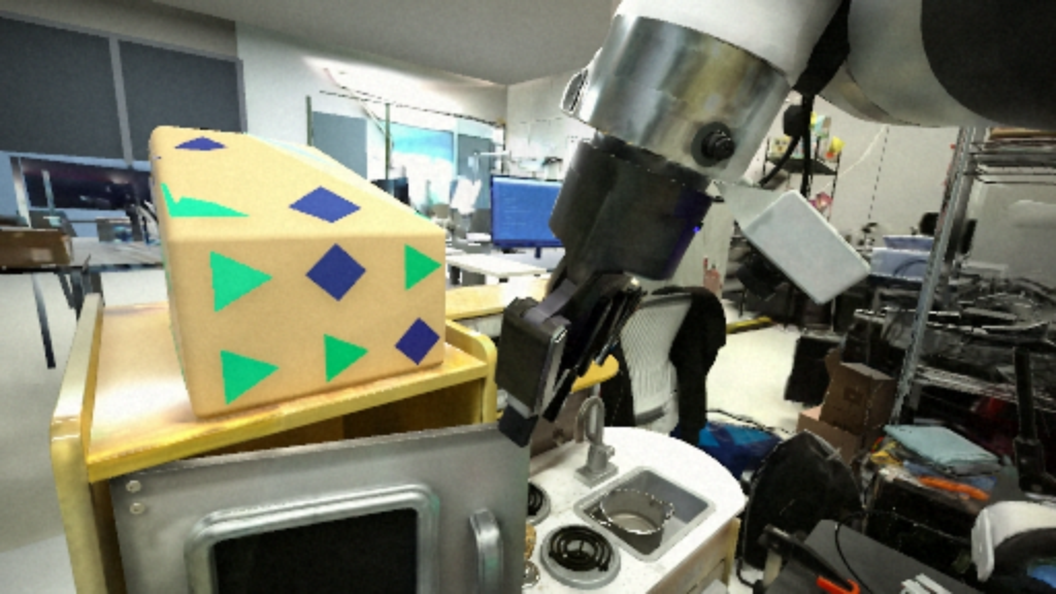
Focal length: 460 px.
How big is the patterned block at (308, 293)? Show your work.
Actual size: about 19.1 cm
Edge pixels: (290, 142), (321, 393)
Size in pixels = sqrt((321 - 290)^2 + (393 - 142)^2) = 253 px
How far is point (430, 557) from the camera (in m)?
0.317
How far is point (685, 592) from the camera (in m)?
0.823
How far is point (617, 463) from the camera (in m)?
1.054
